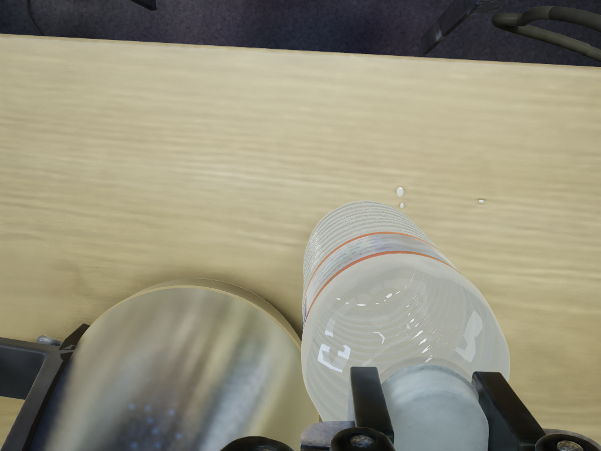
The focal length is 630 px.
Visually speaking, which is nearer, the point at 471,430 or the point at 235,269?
the point at 471,430

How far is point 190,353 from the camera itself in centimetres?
27.3

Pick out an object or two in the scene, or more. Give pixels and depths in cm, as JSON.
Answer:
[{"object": "dark cable", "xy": [519, 28], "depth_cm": 45.7}]

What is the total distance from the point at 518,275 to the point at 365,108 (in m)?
0.130

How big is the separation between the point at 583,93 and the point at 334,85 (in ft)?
0.444

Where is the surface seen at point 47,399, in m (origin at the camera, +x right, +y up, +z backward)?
(-0.113, -0.078, -0.282)

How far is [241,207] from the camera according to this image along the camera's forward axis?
0.358 metres

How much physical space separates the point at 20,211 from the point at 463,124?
10.08 inches

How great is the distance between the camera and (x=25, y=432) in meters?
0.255

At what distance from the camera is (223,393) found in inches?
10.17

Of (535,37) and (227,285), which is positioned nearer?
(227,285)

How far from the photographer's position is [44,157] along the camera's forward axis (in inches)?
14.02

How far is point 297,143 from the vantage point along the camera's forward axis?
1.153ft

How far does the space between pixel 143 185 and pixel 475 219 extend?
0.189m

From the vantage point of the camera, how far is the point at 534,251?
35.9 cm

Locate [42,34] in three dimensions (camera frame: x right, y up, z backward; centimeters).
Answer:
(-44.5, 32.9, -108.4)

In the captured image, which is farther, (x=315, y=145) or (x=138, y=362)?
(x=315, y=145)

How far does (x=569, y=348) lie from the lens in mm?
368
